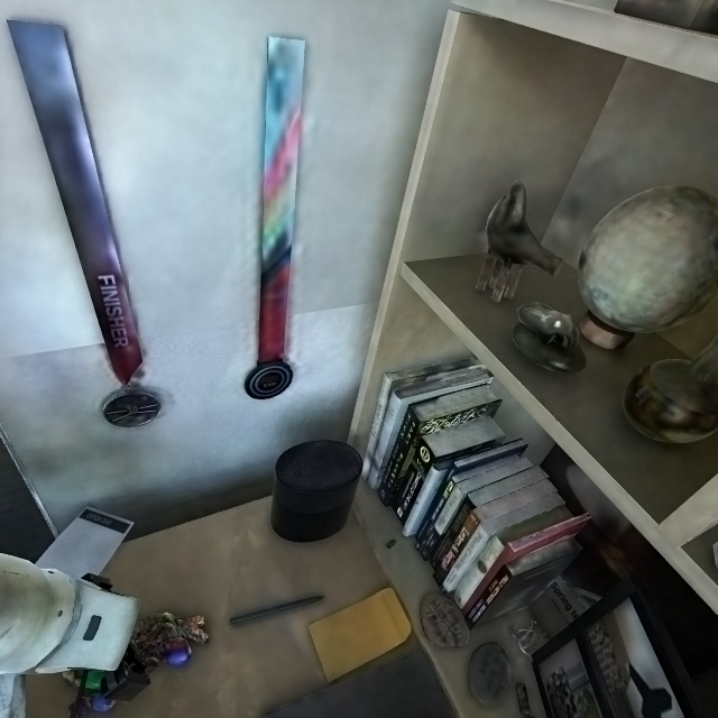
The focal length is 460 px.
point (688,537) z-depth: 12.7 inches
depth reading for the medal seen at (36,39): 15.0 inches
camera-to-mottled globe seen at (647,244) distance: 16.0 inches
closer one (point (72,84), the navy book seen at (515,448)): point (72,84)
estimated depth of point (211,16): 16.9 inches
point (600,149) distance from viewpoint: 23.6 inches
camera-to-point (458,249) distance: 23.9 inches
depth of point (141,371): 25.9 inches
